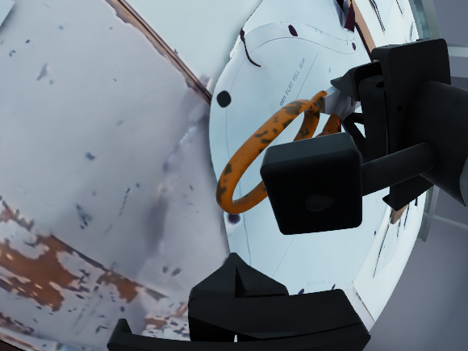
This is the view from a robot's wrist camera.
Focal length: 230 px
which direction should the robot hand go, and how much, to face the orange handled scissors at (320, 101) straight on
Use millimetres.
64 millimeters right and 118 millimeters up
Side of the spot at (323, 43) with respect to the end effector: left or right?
Right
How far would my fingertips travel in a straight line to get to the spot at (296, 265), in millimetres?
184 millimeters
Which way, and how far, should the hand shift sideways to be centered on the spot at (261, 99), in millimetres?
28 millimeters right
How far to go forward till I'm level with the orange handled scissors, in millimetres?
17 millimeters
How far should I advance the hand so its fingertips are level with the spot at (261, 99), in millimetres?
75 millimeters
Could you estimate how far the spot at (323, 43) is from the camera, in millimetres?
246 millimeters
